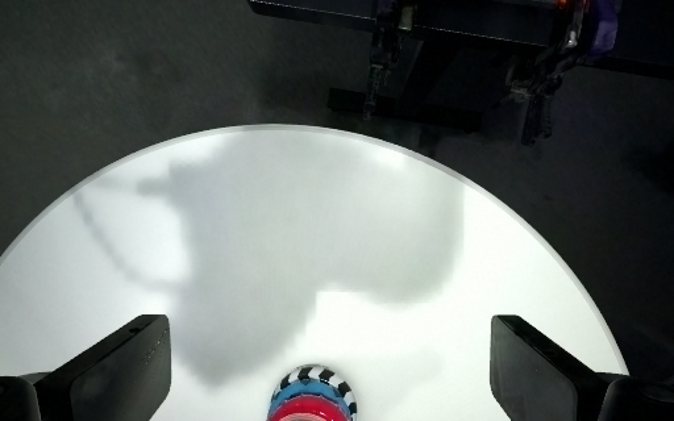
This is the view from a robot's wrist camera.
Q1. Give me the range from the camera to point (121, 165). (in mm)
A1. 474 mm

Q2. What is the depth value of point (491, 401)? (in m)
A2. 0.459 m

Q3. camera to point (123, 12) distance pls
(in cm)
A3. 156.1 cm

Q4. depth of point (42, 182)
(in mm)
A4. 1601 mm

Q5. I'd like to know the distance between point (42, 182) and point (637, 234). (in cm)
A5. 241.1 cm

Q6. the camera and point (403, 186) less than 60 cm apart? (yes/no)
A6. yes

